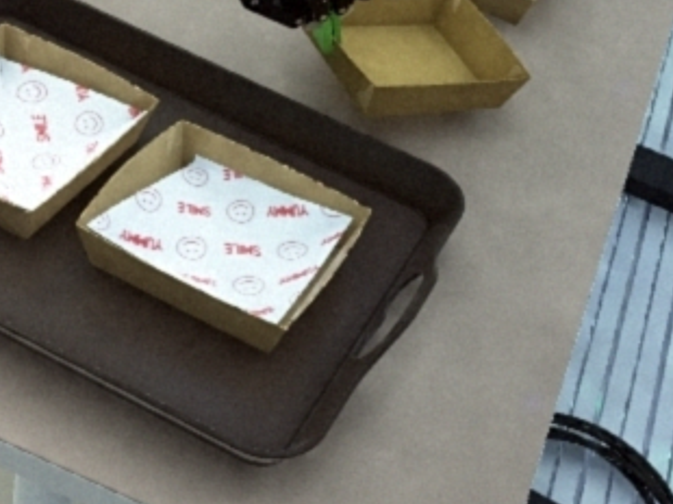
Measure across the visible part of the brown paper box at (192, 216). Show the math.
Actual size ≈ 14.7 cm
Endpoints: (112, 177), (325, 283)
Size in pixels = √((325 − 112)² + (283 − 177)²) = 238 px
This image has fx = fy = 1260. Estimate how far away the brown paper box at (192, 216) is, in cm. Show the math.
Distance from the camera = focal length × actual size ÷ size in pixels = 1260 × 14.7 ÷ 238 = 77.8 cm
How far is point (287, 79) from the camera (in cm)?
95.2
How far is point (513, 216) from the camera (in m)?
0.893
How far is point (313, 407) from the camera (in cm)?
72.0
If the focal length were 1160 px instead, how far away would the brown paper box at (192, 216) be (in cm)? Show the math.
Distance from the camera = focal length × actual size ÷ size in pixels = 1160 × 14.7 ÷ 238 = 71.6 cm
